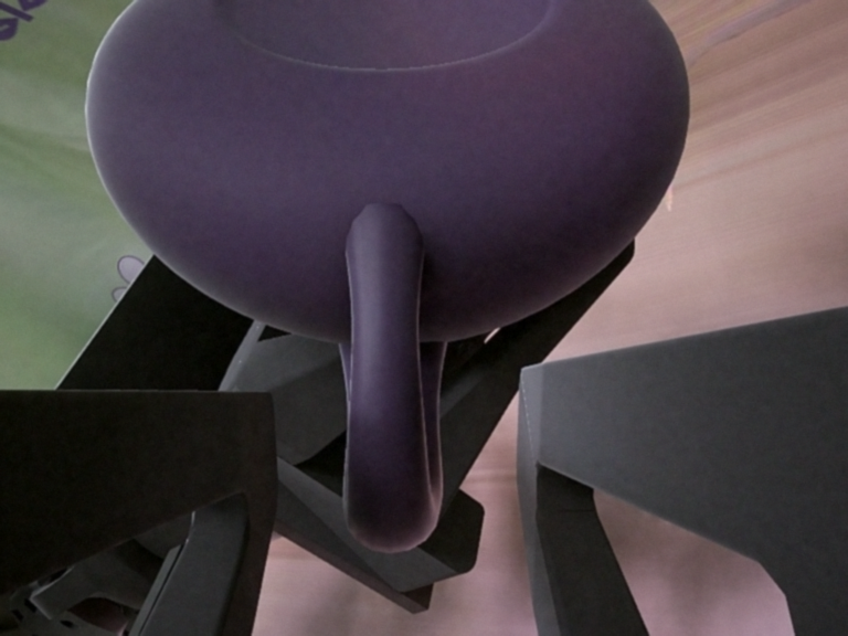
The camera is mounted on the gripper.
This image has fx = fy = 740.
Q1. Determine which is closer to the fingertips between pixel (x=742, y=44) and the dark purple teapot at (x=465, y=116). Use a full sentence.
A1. Out of pixel (x=742, y=44) and the dark purple teapot, the TCP is closer to the dark purple teapot.

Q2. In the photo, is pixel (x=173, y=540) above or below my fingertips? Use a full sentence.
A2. In the photo, pixel (x=173, y=540) is below the fingertips.

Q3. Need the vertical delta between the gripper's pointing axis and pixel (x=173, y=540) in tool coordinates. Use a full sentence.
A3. In the wrist camera image, the vertical offset of pixel (x=173, y=540) from the gripper's pointing line is 72 mm down.

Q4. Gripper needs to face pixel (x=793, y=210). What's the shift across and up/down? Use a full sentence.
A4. The sideways and vertical offset from the gripper's axis to pixel (x=793, y=210) is 136 mm to the right and 3 mm up.

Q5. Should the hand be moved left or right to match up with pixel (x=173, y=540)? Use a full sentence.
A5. To bring the tool in line with pixel (x=173, y=540), nudge it left.

